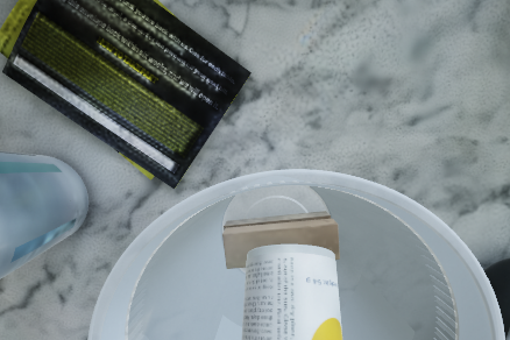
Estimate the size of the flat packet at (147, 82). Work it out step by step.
True size ≈ 14.3 cm
Edge pixels: (33, 5), (214, 128)
Apparent size = √((214 − 33)² + (128 − 5)²) = 219 px
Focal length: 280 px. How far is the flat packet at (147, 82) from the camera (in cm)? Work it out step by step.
Distance = focal length × true size ÷ apparent size = 280 × 14.3 ÷ 219 = 18.3 cm
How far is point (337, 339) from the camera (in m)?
0.07
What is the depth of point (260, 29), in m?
0.19
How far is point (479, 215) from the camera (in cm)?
21.0
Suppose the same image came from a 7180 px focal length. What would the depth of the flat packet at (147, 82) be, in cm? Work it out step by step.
Distance = focal length × true size ÷ apparent size = 7180 × 14.3 ÷ 219 = 468.8 cm
